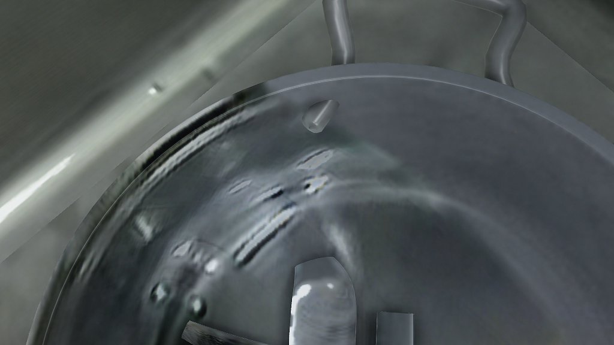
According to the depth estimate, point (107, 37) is 33.8 centimeters from the camera.
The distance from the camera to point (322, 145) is 33.5 centimeters.
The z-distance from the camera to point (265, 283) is 34.9 centimeters.
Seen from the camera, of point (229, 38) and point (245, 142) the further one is point (229, 38).
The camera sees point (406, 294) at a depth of 34.3 centimeters.
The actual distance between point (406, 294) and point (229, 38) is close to 16.9 centimeters.
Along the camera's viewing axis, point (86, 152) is 36.4 centimeters out.
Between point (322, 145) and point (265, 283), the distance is 7.6 centimeters.
